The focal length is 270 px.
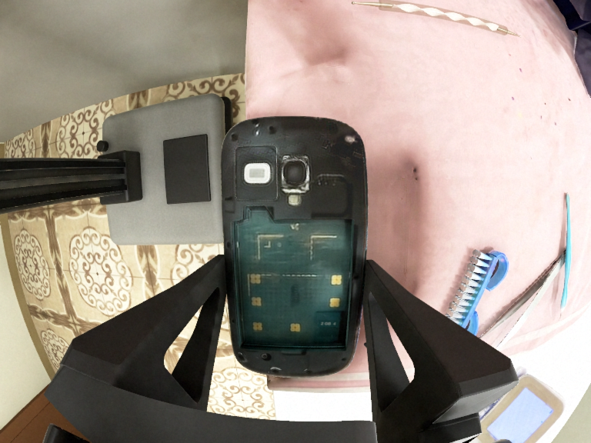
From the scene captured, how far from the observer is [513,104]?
0.125 m

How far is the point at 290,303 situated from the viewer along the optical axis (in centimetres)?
11.8

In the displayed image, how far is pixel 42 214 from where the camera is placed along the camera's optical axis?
1006 mm

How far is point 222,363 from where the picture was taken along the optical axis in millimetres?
1092

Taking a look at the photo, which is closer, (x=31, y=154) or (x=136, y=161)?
(x=136, y=161)

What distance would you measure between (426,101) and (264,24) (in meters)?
0.103

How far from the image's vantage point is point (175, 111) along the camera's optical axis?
71.8 cm

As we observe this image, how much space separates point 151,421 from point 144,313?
0.034 metres

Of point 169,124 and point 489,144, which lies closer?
point 489,144

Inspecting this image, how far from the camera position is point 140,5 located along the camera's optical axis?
37.3 centimetres

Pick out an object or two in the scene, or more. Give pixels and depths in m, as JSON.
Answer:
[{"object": "turquoise cuticle pusher", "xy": [569, 241], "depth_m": 0.130}, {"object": "blue nail brush", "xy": [464, 310], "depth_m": 0.140}, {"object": "metal tweezers", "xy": [515, 306], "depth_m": 0.146}]

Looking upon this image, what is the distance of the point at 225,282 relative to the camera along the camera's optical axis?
0.114 m

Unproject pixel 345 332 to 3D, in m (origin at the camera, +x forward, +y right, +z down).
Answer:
(0.119, 0.024, 0.053)

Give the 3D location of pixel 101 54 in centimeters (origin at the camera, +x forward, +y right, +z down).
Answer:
(52.2, -55.5, -48.0)

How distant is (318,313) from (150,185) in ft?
2.658

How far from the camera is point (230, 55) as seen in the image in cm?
72.0

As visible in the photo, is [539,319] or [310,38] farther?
[539,319]

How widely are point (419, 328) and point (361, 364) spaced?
11.8 cm
